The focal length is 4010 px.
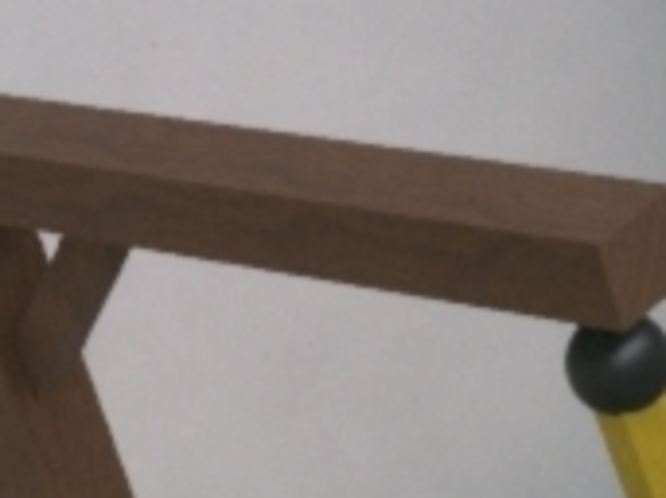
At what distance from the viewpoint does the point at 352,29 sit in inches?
57.75

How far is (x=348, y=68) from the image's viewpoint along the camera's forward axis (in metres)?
1.468

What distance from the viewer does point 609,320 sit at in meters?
0.857

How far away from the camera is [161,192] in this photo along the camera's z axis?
94.7 cm

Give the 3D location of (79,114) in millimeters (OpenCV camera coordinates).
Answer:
(-63, -33, 993)

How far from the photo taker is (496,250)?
871mm

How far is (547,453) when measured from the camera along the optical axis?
1.562 m

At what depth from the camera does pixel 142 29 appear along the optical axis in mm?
1400

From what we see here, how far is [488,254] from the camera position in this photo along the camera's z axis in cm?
87.4

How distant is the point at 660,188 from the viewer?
0.862 m
